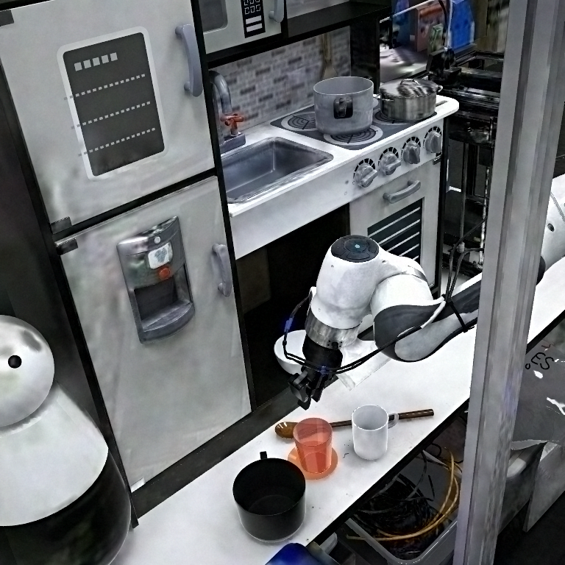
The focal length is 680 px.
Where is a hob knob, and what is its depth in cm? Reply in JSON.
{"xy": [366, 171], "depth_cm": 131.2}
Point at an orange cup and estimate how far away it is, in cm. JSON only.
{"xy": [312, 438], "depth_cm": 133.1}
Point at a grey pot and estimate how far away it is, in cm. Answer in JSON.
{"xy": [340, 96], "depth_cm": 130.3}
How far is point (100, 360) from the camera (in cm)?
104.9
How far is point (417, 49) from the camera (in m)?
1.977
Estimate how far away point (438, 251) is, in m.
1.616
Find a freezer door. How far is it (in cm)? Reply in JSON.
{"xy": [145, 117], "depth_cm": 94.7}
